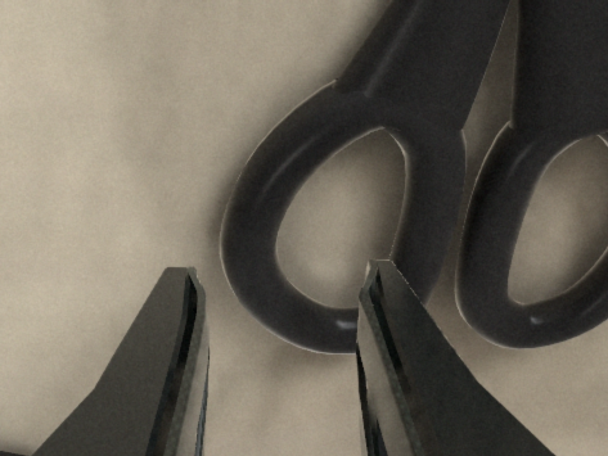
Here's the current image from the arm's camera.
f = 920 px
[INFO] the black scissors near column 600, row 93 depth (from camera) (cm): 12.5
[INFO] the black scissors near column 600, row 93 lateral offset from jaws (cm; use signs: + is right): 4.3
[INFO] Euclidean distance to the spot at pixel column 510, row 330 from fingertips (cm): 4.7
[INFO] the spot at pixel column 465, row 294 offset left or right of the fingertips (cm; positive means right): 3.1
